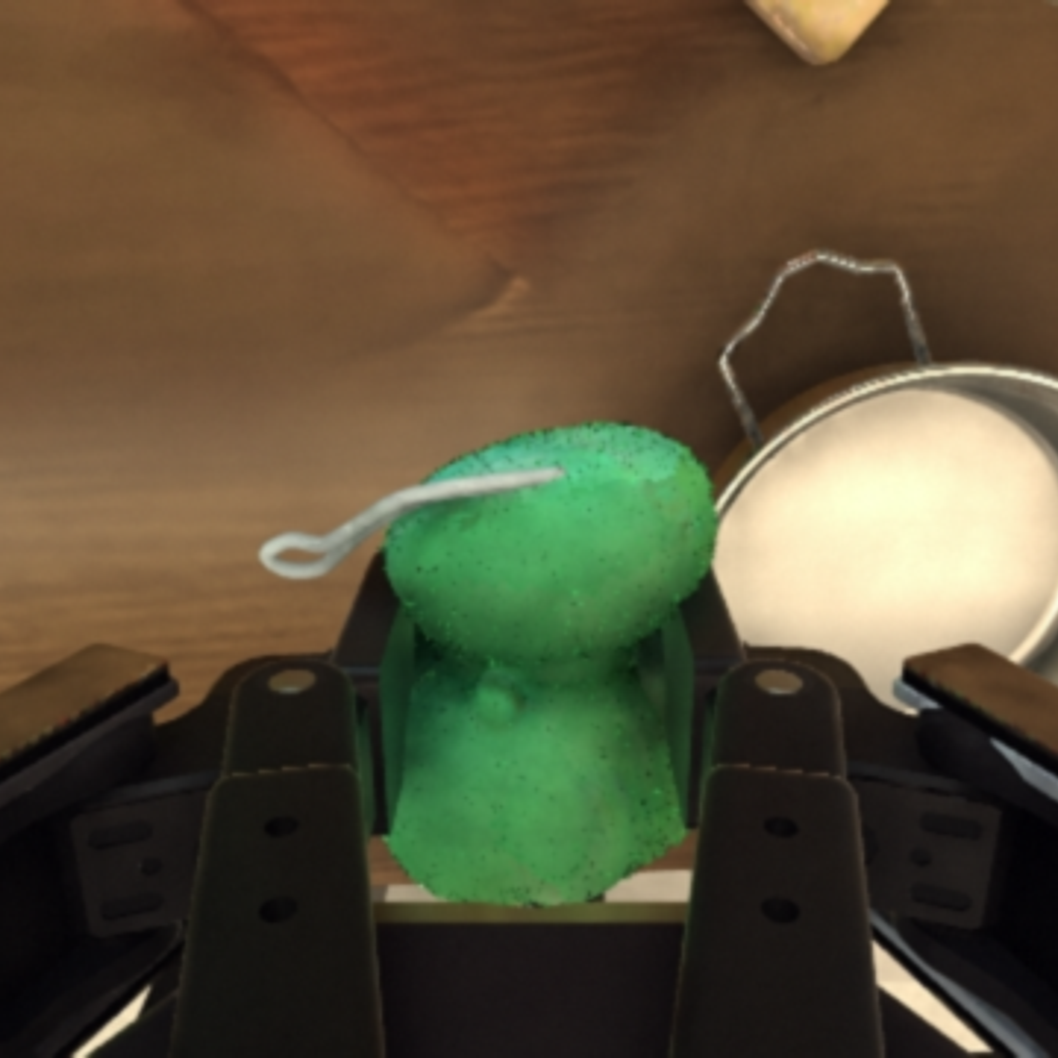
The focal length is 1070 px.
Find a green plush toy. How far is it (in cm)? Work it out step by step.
Location: (542, 818)
Endpoints: (459, 458), (638, 866)
Apparent size = √((638 - 459)² + (866 - 458)²) = 446 px
Physical size ≈ 5.6 cm
Distance from the camera = focal length · physical size / apparent size = 1070 · 5.6 / 446 = 13.4 cm
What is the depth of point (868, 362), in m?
0.217
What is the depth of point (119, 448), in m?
0.224
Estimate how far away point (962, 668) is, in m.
0.102
